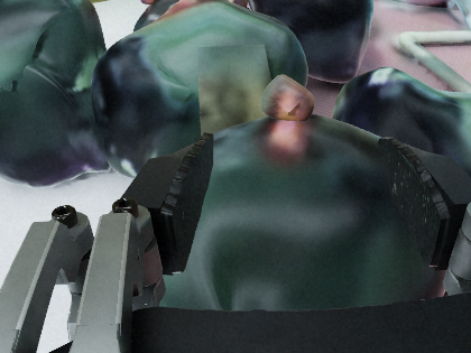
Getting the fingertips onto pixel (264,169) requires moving 1.2 cm left, 1.9 cm down and 1.4 cm forward.
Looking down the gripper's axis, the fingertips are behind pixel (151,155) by 12.9 cm.
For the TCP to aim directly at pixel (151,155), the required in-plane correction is 10.4 cm left and 6.7 cm down.
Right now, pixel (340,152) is 2.8 cm from the gripper tips.
